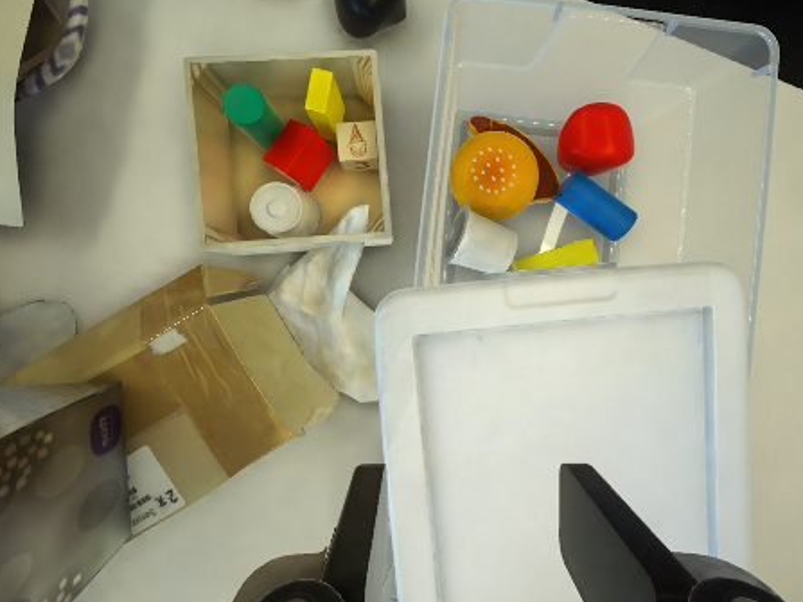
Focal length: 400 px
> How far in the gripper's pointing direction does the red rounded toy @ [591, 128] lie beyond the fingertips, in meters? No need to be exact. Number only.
0.20
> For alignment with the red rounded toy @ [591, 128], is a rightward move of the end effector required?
Yes.
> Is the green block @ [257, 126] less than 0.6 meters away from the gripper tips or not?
Yes.
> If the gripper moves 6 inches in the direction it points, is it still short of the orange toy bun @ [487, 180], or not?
Yes.
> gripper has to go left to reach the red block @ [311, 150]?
Yes.
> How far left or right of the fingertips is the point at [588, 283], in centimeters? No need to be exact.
8 right
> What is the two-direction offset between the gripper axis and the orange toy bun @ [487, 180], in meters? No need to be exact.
0.04 right, then 0.13 up
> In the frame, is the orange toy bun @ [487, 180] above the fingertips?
Yes.
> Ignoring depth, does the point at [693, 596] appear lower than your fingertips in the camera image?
Yes.
